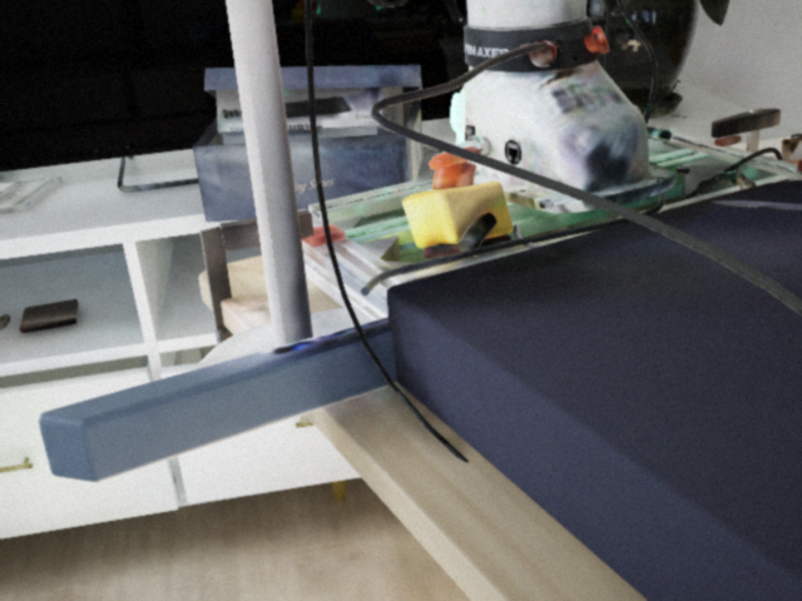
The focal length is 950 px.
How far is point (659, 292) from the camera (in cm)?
62.5
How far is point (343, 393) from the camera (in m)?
0.663
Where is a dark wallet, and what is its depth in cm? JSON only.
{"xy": [65, 308], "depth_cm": 163.4}
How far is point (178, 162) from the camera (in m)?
1.725
